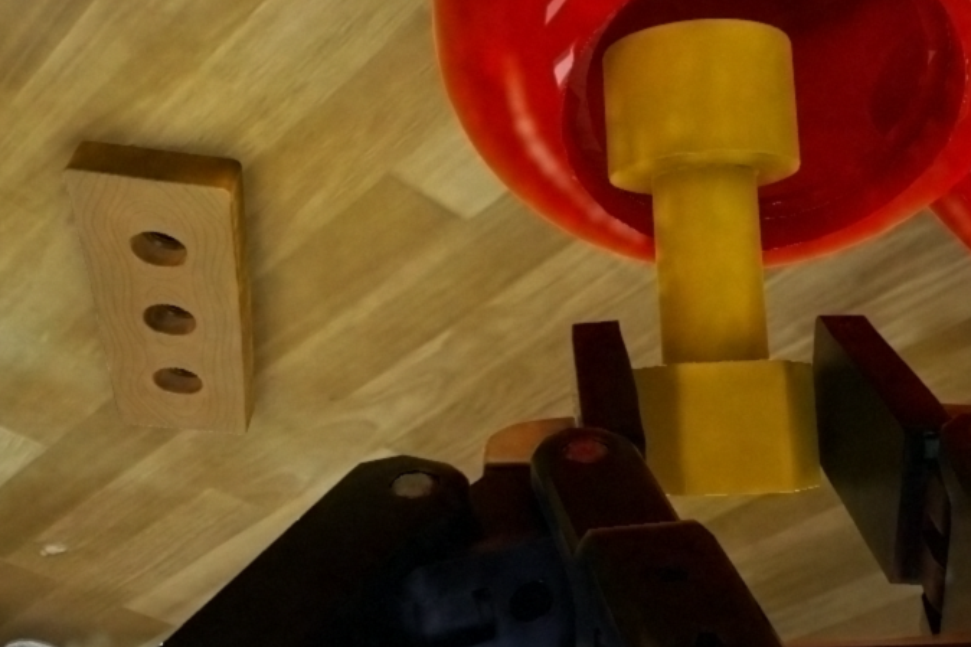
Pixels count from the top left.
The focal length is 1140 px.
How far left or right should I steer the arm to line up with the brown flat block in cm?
Left: 11.1 centimeters.

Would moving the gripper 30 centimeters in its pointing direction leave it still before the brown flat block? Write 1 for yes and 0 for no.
0

